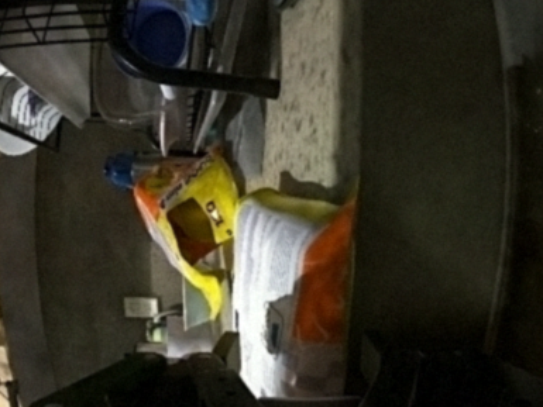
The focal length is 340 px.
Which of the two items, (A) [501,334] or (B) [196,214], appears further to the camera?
(B) [196,214]

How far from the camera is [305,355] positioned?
134 mm

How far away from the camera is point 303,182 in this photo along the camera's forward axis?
20.6 centimetres

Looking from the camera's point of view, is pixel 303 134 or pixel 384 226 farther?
pixel 303 134

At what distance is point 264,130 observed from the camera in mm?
306

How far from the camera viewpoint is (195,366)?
0.102 meters

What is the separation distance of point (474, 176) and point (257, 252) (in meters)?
0.151

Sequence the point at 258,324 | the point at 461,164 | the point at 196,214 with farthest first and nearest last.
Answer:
the point at 196,214, the point at 461,164, the point at 258,324

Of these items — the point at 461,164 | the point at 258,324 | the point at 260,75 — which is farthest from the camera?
the point at 260,75

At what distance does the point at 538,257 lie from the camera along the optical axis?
0.590ft

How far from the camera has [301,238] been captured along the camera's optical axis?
0.461 feet

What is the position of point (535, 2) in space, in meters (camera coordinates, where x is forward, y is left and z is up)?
(0.164, -0.194, 0.149)

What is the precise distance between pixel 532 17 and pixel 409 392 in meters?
0.263

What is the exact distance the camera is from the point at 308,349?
134mm

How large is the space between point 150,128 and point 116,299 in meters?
0.688

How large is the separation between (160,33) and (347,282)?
1.346 feet

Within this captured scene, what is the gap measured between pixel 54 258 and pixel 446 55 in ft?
3.873

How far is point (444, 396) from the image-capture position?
9.6 centimetres

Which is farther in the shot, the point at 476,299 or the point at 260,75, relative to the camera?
the point at 260,75

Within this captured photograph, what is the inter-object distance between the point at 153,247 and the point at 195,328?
17.16 inches

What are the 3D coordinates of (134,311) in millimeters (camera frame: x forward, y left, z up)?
(1036, 460, -364)

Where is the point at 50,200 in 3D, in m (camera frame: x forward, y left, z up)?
(0.950, 0.727, 0.003)

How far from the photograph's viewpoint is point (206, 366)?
0.103 m
